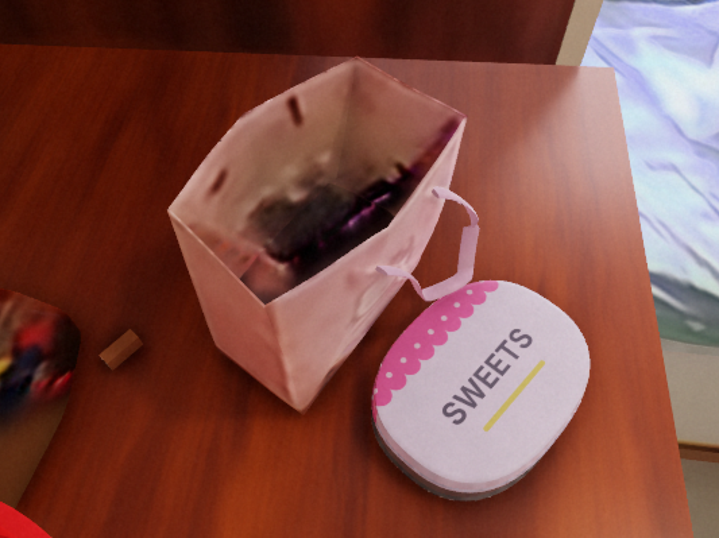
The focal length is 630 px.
For the pink paper gift bag @ column 314, row 320, the width is 15cm.
From the look of it, the small brown block @ column 116, row 359 is 35cm from the camera.
